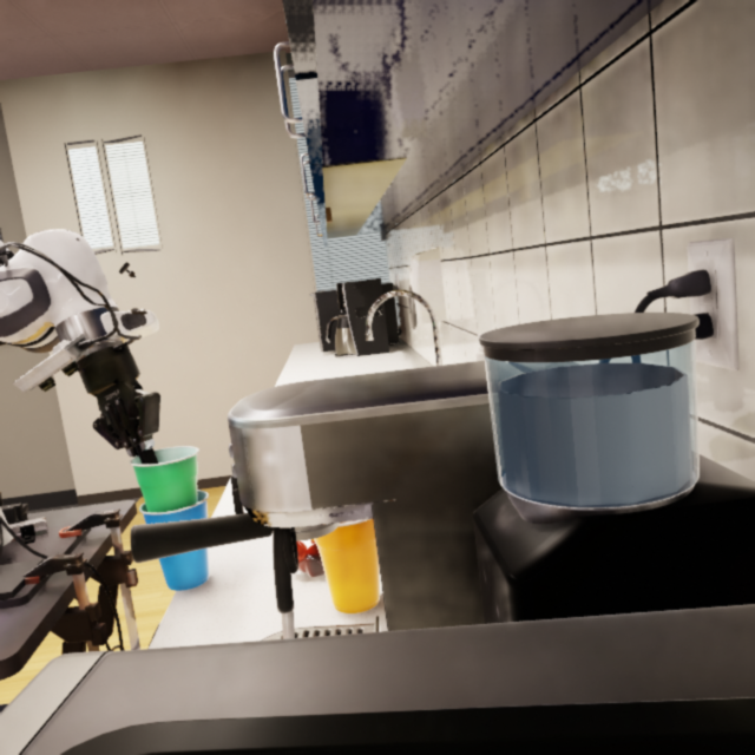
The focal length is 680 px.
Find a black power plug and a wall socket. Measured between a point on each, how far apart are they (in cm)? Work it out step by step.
Black power plug: pixel (695, 283), depth ≈ 64.4 cm
Wall socket: pixel (720, 303), depth ≈ 63.9 cm
Offset in the image plane ≈ 2.8 cm
Depth offset = 64.4 - 63.9 = 0.5 cm
Straight-line distance = sqrt(offset in the image plane^2 + depth offset^2) = sqrt(2.8^2 + 0.5^2) = 2.8 cm
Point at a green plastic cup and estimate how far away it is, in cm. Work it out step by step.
Pixel: (178, 490)
Edge pixels: (139, 485), (198, 473)
Apparent size = sqrt((198 - 139)^2 + (485 - 473)^2) = 60 px
Real size ≈ 7.7 cm
Depth = focal length * real size / apparent size = 680 * 7.7 / 60 = 87.3 cm
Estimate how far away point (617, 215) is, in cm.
84.9
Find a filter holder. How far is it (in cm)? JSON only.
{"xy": [228, 526], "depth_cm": 58.4}
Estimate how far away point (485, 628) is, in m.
0.232
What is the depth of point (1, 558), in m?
1.122
